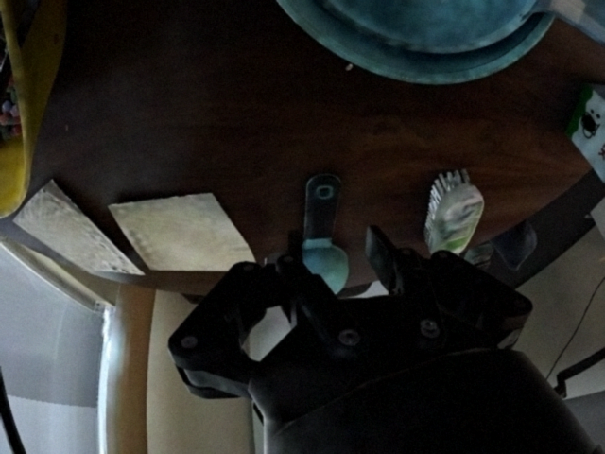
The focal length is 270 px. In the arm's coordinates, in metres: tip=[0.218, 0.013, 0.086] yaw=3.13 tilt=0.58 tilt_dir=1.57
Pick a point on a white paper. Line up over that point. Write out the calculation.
White paper: pixel (161, 243)
Where the gripper would land: (327, 206)
Error right in the image ≈ -0.143 m
Error up in the image ≈ -0.048 m
Image right, in the arm's axes = (cos(yaw), sin(yaw)) = (cos(3.13), sin(3.13)) = (-1.000, 0.012)
Image up, in the arm's axes = (-sin(yaw), cos(yaw)) = (-0.012, -1.000)
Move = error right × image right + error up × image up = -0.143 × (-1.000, 0.012) + (-0.048) × (-0.012, -1.000) = (0.144, 0.046) m
Target = tip + move = (0.218, 0.013) + (0.144, 0.046) = (0.362, 0.059) m
Distance to move = √(0.144² + 0.046²) = 0.151 m
Lined up already (within 0.02 m)? 0.151 ≥ 0.02, so no
